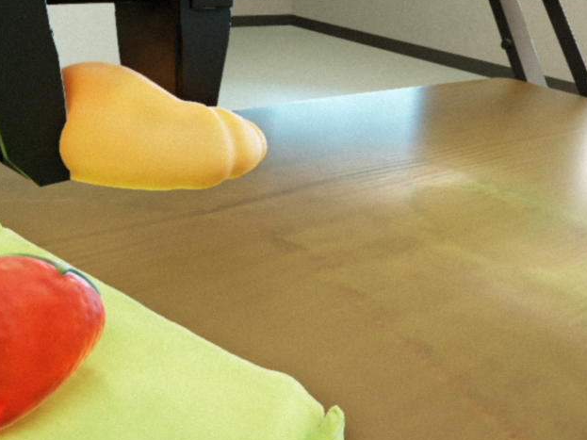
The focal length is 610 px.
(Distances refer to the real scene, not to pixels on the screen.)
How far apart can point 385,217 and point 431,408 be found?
0.128 meters

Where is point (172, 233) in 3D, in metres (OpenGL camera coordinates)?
(-0.052, -0.006, -0.261)

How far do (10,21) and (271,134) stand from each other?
0.287 m

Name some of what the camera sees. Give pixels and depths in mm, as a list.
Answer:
- orange croissant [197,138]: 129 mm

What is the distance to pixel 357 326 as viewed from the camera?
0.207m

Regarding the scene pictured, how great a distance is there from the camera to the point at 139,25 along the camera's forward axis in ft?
0.479

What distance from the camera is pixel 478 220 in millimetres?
291

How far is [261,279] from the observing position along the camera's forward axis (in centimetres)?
23.1

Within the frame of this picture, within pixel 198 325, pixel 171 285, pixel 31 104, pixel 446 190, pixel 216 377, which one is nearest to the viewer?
pixel 31 104

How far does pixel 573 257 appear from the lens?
0.263 metres

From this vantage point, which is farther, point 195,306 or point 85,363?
point 195,306

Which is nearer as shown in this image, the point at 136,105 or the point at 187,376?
the point at 136,105

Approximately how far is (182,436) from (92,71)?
0.092 meters

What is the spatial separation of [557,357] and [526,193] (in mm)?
148

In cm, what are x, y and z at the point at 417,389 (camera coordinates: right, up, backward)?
(3.7, -5.0, -18.0)

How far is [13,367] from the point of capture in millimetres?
144

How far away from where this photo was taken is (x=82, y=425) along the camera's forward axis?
0.156 metres

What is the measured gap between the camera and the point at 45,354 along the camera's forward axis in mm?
147
